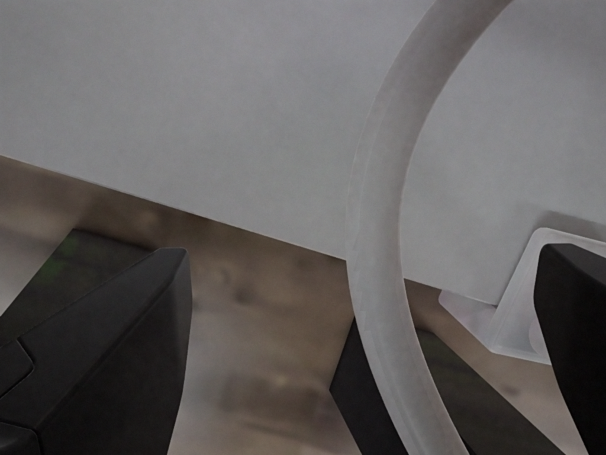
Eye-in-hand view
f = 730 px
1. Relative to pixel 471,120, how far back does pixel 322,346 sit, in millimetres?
About 830mm.
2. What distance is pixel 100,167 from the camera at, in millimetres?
329mm from the camera.
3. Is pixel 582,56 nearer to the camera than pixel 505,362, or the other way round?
That's pixel 582,56.
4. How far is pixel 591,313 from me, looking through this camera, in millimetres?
Its depth is about 90mm.
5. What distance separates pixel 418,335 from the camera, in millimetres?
That's 1156mm.
